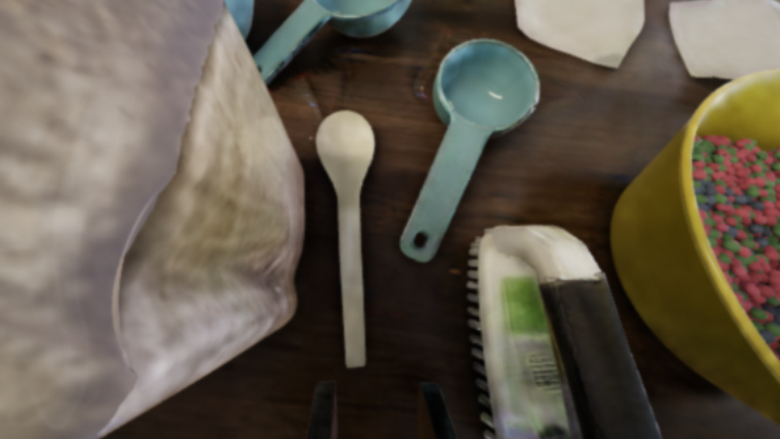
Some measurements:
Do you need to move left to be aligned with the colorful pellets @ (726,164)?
no
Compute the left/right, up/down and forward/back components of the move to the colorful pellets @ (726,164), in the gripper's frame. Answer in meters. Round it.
right by 0.19m; up by 0.08m; forward by 0.06m
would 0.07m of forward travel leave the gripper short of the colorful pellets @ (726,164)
no
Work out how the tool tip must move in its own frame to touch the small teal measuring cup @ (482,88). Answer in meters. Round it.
right by 0.08m; up by 0.13m; forward by 0.11m
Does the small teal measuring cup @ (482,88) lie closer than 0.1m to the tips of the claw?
no
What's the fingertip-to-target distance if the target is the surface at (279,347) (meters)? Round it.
approx. 0.06m
